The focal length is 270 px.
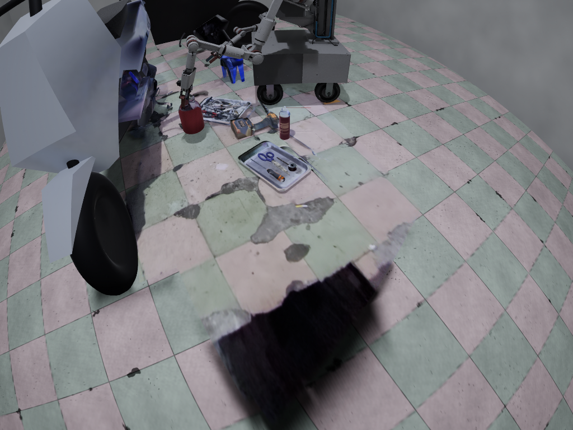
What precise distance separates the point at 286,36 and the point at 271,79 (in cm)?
43.2

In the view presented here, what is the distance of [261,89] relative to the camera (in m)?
1.55

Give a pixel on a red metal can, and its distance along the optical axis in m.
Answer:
(196, 122), 1.322 m

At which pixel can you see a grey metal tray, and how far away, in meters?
(295, 176), 1.272 meters

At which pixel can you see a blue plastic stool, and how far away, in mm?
(234, 62), 1729 mm

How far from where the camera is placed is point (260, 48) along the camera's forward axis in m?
1.18

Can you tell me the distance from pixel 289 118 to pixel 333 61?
456 mm

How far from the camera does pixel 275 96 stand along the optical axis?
159.9 centimetres

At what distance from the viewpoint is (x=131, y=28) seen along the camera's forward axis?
42.87 inches

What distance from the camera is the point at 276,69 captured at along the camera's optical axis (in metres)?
1.38

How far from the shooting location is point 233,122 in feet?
4.74

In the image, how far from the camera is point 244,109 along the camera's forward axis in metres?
1.58

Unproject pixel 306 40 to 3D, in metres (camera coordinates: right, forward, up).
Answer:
(0.126, 1.476, 1.106)

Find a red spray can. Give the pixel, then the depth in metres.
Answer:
(285,111), 1.306 metres

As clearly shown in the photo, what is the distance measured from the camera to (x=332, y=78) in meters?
1.46

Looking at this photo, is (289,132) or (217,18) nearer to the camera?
(289,132)

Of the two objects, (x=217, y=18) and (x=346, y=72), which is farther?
(x=217, y=18)

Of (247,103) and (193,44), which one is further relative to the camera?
(247,103)

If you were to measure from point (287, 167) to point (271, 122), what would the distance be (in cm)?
34.0

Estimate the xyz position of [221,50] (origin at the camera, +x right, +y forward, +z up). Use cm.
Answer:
(-29.6, 106.3, 75.5)

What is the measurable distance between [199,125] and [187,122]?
71 mm
